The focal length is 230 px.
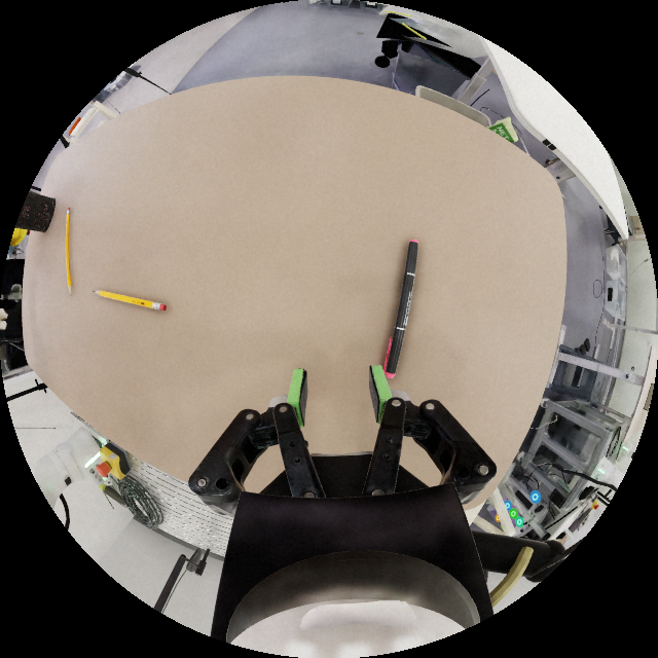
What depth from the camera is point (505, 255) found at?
0.663ft

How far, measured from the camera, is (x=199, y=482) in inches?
2.84

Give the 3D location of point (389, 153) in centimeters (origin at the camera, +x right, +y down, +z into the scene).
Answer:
(6.4, -18.8, 18.7)

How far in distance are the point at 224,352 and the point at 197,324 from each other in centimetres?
4.1

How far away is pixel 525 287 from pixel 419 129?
0.23 metres

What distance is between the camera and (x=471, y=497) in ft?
0.23

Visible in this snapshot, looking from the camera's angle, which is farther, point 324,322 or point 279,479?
point 324,322

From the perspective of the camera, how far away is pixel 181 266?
200mm

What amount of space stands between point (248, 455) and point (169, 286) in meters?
0.20

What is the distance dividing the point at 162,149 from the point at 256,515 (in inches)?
14.75

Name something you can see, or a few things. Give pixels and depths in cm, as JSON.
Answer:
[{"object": "emergency stop button", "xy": [109, 455], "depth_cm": 32.7}, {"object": "black marker", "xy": [408, 286], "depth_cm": 19.6}]

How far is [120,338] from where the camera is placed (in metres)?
0.21

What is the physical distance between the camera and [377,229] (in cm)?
19.9

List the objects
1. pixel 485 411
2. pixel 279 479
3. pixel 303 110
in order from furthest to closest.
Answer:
pixel 485 411, pixel 303 110, pixel 279 479

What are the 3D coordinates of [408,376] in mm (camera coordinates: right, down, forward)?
(81, 49, 218)

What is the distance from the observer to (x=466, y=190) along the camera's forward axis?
0.19 meters

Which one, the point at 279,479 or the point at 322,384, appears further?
the point at 322,384

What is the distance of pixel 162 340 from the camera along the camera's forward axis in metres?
0.21
